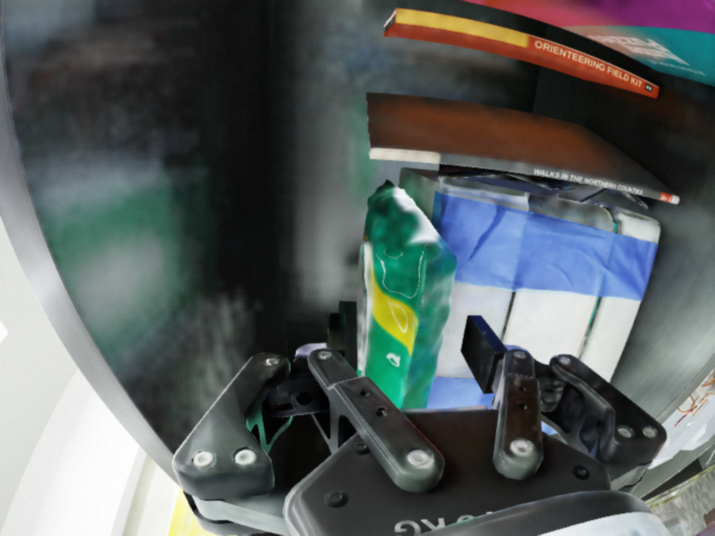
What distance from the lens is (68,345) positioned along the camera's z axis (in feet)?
0.381

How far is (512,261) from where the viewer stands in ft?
0.656

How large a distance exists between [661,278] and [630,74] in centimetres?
15.4

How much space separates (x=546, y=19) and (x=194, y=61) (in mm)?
222

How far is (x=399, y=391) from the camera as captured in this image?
16.6 cm

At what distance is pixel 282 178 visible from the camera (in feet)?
1.473

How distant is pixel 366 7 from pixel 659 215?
0.366m

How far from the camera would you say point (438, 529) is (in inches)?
1.43

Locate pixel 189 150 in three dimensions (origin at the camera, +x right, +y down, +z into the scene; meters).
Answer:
(-0.107, -0.075, 0.193)

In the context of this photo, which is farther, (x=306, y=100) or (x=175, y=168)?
(x=306, y=100)

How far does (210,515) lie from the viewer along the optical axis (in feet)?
0.211

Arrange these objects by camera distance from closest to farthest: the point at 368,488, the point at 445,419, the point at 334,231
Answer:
the point at 368,488 → the point at 445,419 → the point at 334,231

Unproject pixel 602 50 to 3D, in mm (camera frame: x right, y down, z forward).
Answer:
(238, -211, 227)

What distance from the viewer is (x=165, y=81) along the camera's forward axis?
0.147 metres

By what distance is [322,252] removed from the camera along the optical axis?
0.518 metres

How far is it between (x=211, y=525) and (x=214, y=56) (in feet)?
0.870

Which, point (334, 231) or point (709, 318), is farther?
point (334, 231)

